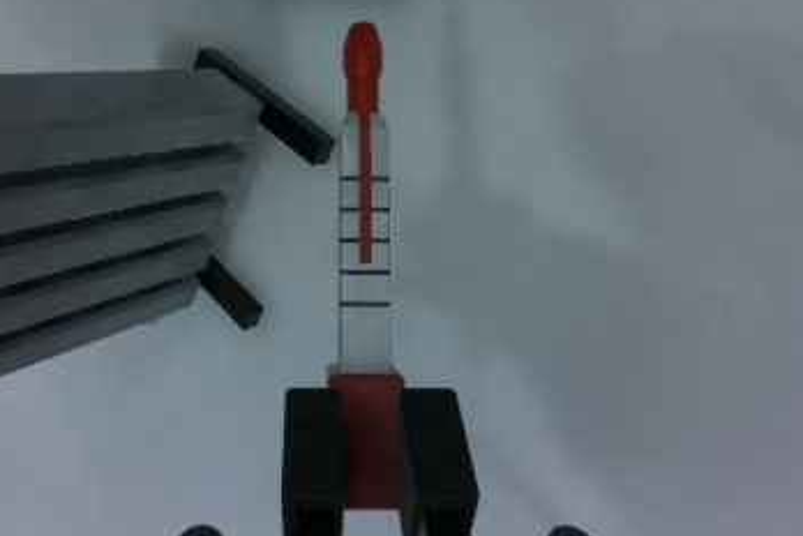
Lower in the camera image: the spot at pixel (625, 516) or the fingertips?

the spot at pixel (625, 516)

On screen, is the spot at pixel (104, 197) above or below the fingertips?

above

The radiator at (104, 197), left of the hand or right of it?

left

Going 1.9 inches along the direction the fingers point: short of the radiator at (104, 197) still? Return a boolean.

true

